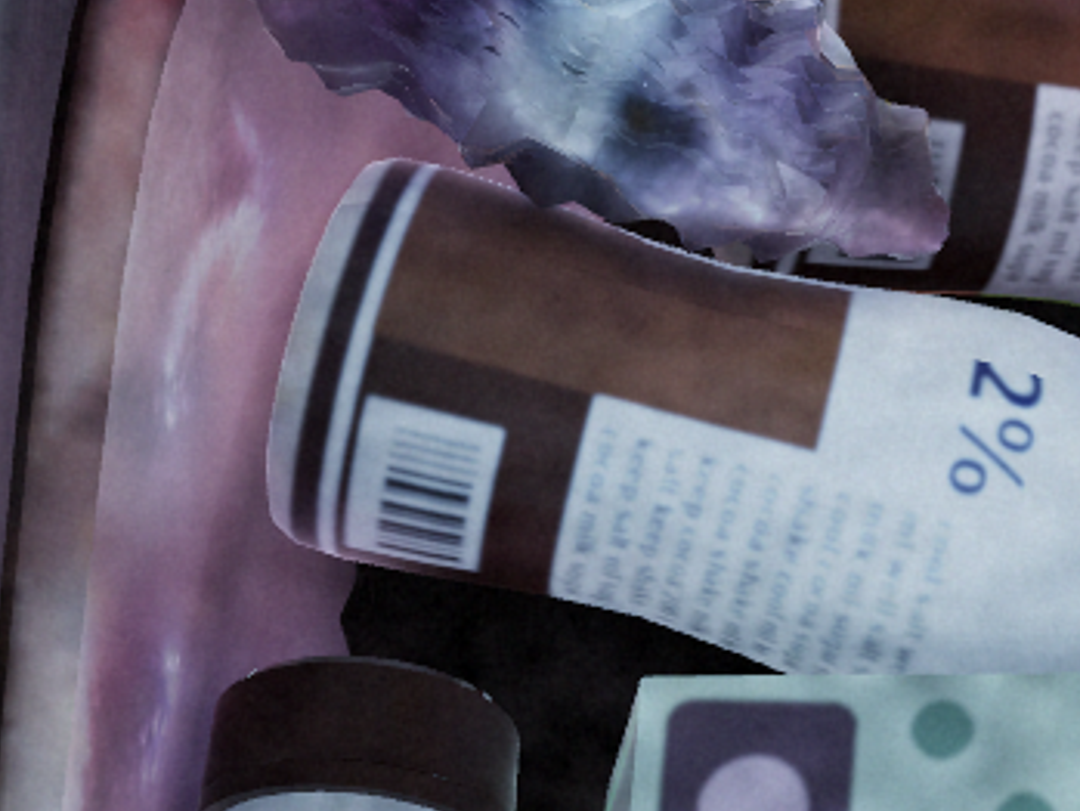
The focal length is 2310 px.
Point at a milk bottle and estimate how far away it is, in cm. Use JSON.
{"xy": [806, 484], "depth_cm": 28.1}
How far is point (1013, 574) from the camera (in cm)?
27.7
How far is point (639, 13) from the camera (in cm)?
28.4
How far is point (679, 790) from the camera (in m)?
0.262
